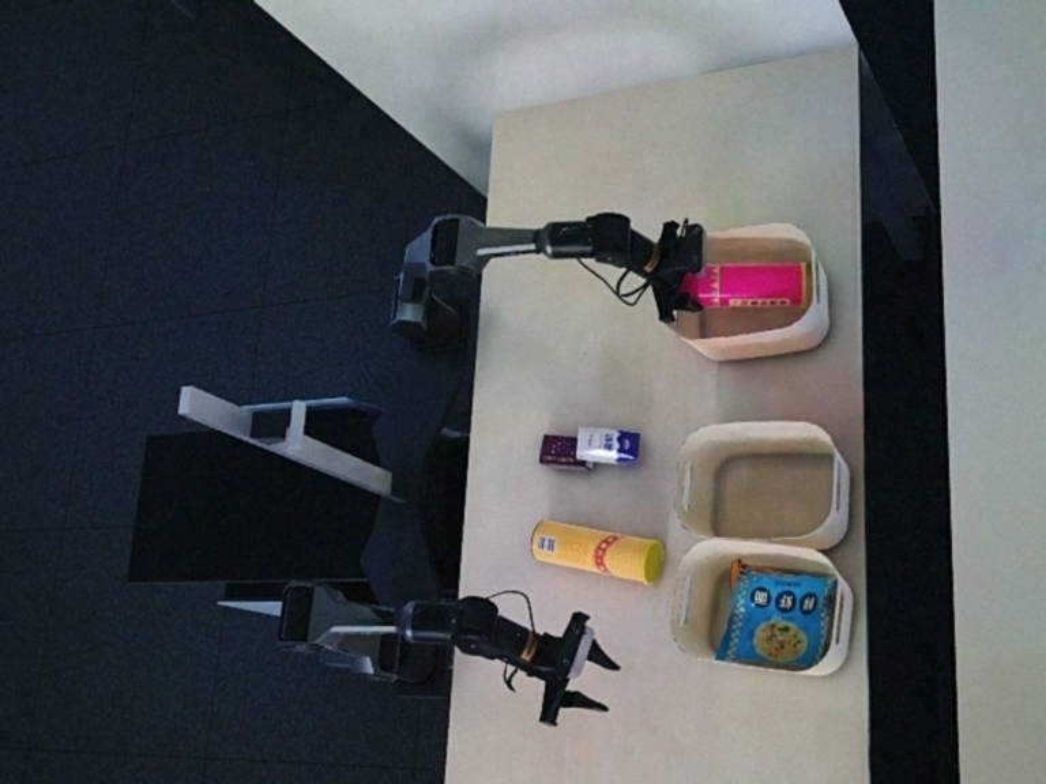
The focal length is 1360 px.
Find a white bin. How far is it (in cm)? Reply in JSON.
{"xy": [747, 466], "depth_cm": 216.3}
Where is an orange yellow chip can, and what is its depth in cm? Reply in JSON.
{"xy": [619, 561], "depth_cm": 214.5}
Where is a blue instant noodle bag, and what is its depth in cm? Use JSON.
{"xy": [801, 619], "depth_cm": 196.0}
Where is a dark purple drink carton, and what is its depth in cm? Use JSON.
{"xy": [556, 458], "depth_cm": 228.7}
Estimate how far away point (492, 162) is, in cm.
257.0
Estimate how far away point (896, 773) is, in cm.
264.5
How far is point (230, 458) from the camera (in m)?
2.635
